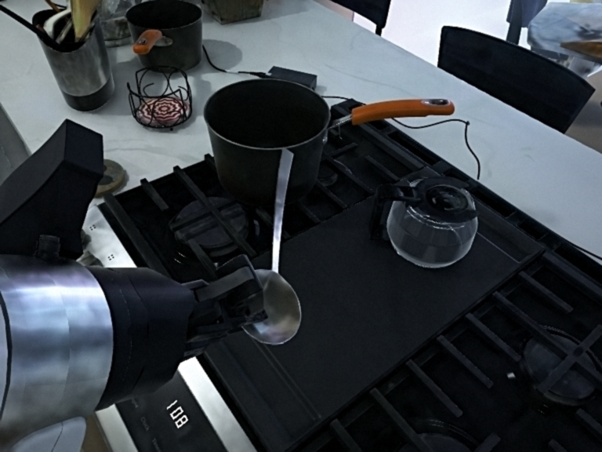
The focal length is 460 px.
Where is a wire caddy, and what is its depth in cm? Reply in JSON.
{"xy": [183, 107], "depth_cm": 90.6}
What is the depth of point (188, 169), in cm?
80.5
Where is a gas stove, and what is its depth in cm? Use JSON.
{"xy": [527, 282], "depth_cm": 65.4}
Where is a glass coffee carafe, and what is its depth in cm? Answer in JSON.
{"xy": [440, 239], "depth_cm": 61.4}
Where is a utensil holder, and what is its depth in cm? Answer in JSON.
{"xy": [88, 67], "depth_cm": 88.1}
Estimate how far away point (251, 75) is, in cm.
109.0
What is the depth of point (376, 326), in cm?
59.2
